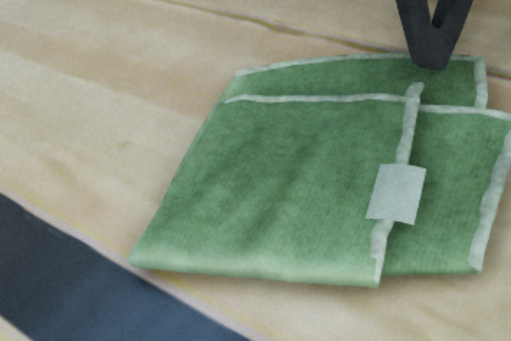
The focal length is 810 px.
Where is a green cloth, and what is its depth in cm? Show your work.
Pixel: (327, 164)
Edge pixels: (178, 165), (508, 173)
Size in pixels = √((508 − 178)² + (173 − 165)²) = 330 px
True size ≈ 11.1 cm
Distance = focal length × true size ÷ size in pixels = 810 × 11.1 ÷ 330 = 27.2 cm
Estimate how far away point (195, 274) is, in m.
0.268
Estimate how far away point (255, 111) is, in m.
0.307
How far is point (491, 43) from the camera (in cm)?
31.0
